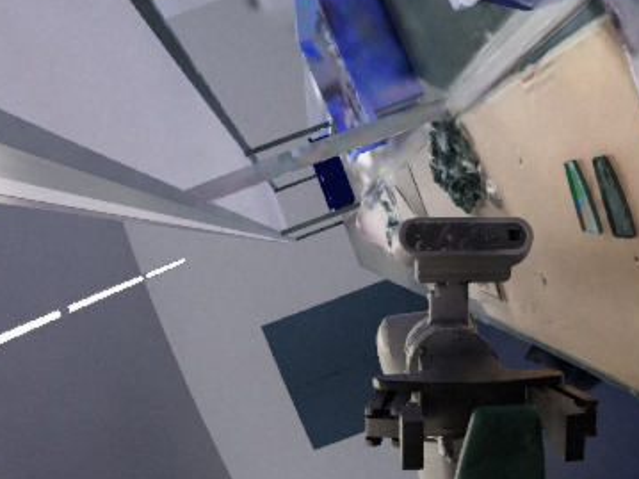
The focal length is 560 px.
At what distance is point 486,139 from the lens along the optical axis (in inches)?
29.56

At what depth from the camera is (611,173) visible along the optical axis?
1.463 feet

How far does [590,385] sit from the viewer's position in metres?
1.225

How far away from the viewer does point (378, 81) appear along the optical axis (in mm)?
1014

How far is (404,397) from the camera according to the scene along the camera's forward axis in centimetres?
22.4

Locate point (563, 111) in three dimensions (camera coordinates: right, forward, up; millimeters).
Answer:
(239, 507, 127)

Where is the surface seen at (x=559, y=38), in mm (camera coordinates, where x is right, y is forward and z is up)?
(221, 465, 188)

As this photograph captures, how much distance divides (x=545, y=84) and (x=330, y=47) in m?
1.088

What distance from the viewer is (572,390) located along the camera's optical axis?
215 millimetres

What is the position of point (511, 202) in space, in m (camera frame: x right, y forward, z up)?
(0.266, 0.744, 0.052)

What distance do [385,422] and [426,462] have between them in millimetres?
311

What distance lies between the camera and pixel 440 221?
14.16 inches

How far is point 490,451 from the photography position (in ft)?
0.529

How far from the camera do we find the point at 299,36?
5.043 feet
